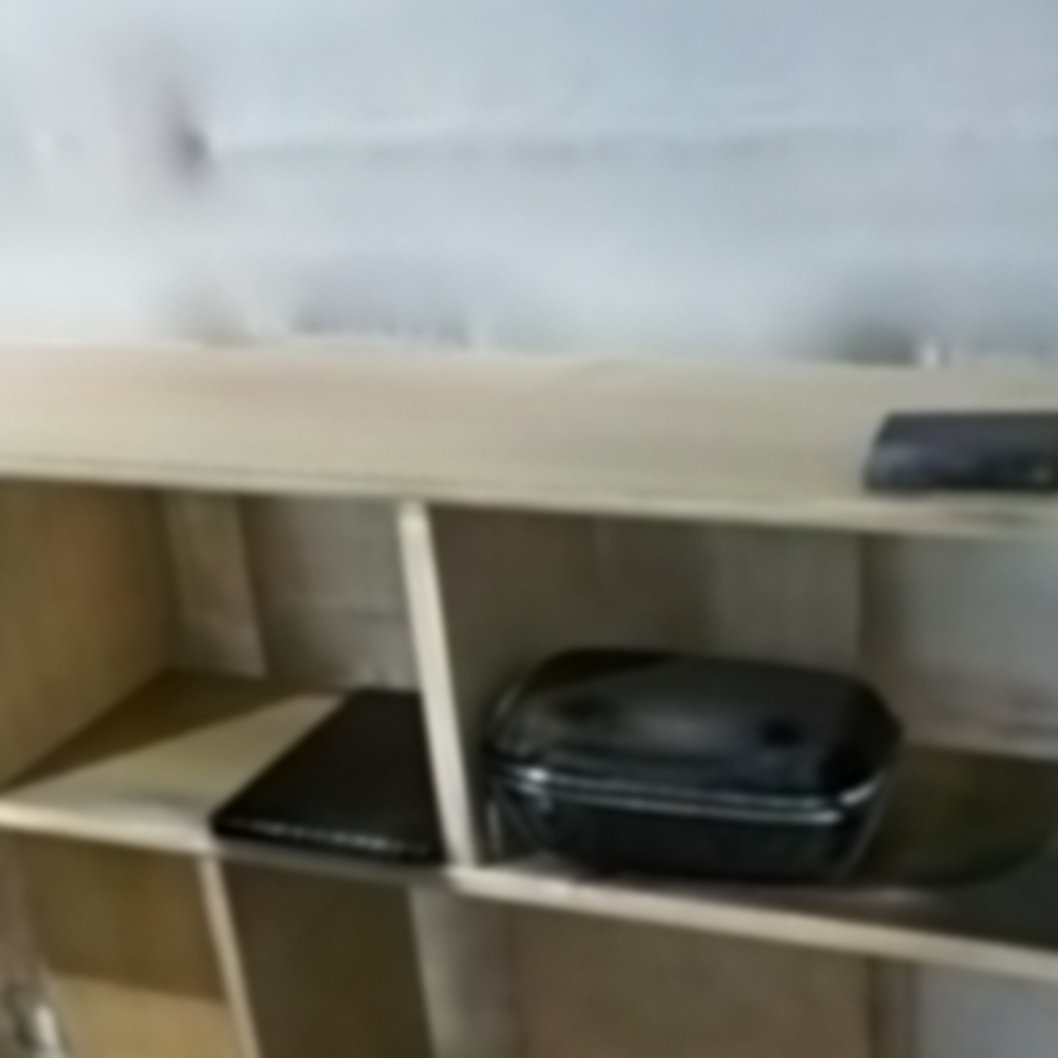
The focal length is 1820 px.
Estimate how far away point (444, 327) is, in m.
1.316
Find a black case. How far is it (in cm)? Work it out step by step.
Location: (660, 765)
Opposite edges: (481, 746), (888, 787)
Size in pixels = √((888 - 481)² + (787 - 746)²) = 409 px
Real size ≈ 25.4 cm
Depth = focal length × real size / size in pixels = 1820 × 25.4 / 409 = 113.0 cm
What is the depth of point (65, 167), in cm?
137.4
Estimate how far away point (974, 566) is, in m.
1.247
